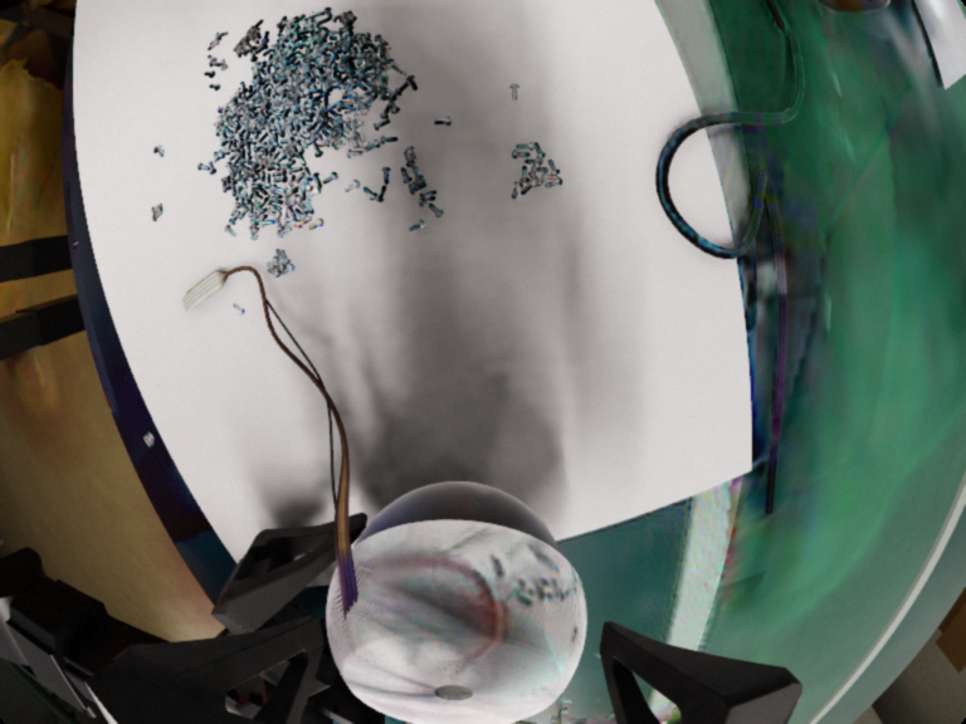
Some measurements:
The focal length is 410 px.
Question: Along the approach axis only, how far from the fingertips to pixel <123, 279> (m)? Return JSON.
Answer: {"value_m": 0.06}

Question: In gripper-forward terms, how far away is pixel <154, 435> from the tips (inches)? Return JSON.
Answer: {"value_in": 3}

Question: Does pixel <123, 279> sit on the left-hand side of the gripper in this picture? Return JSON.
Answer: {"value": true}

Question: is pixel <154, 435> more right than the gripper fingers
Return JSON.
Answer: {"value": false}

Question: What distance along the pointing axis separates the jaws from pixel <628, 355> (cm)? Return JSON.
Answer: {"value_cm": 7}

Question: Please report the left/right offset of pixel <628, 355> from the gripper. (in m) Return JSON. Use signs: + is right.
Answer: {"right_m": 0.08}

